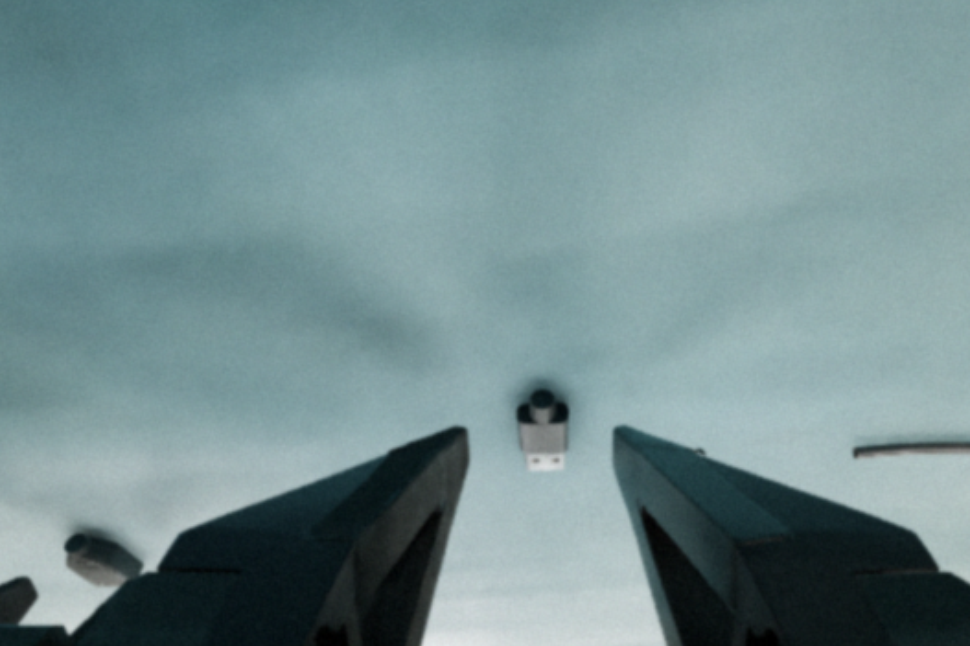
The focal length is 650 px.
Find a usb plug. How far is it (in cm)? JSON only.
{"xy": [549, 429], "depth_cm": 17.6}
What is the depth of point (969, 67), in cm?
10.4
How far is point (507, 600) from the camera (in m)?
0.318
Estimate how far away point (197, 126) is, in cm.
11.1
